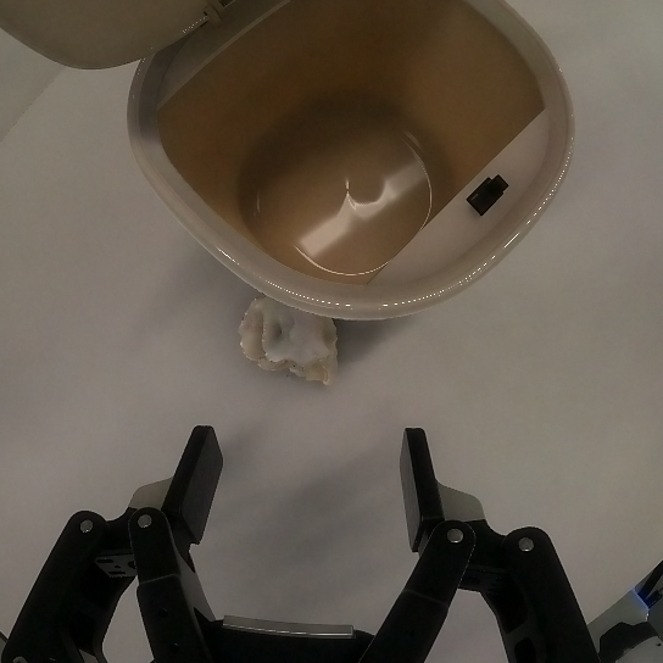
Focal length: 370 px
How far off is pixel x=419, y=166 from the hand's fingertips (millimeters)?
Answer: Approx. 177 millimetres
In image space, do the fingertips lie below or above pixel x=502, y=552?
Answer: Above
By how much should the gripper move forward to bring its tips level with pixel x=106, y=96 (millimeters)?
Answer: Approx. 175 millimetres
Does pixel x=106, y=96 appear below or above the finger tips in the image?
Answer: Above
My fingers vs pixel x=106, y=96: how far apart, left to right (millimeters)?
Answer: Left: 176 millimetres
